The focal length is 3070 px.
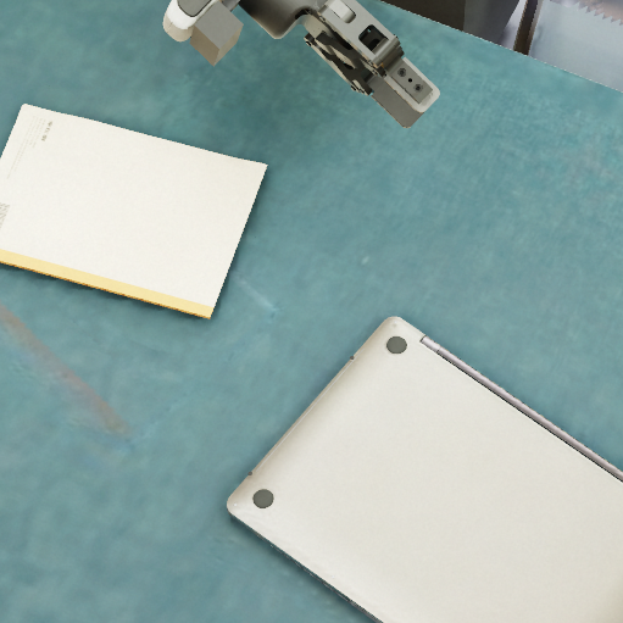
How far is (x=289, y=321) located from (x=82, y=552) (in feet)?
0.829

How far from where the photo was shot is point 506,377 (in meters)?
2.397

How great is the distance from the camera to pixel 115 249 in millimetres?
2440

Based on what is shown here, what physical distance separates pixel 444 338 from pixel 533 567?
0.211 metres

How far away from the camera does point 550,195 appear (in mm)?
2472

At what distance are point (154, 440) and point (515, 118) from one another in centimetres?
40.8

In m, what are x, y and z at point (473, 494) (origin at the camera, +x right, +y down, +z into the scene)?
(0.123, 0.139, 2.334)

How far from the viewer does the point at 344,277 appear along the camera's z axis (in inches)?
96.04

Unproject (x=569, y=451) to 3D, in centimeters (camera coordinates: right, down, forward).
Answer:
(19.8, 10.7, 235.1)

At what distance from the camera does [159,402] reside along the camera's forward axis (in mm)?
2389

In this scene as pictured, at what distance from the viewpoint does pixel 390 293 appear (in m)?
2.432

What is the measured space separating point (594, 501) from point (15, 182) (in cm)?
53.5

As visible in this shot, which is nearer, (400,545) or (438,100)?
(400,545)

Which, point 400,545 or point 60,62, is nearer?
point 400,545

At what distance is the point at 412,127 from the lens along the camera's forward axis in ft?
8.212

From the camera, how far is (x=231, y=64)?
2533 mm
